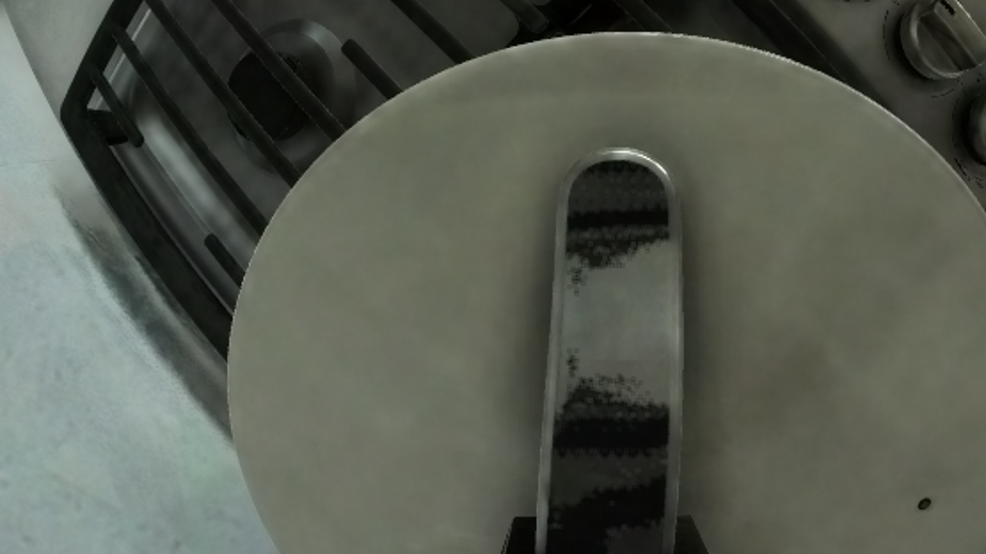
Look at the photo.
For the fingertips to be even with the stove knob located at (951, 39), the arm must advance 121 millimetres.
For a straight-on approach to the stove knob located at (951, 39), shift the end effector 176 millimetres right and 147 millimetres up.
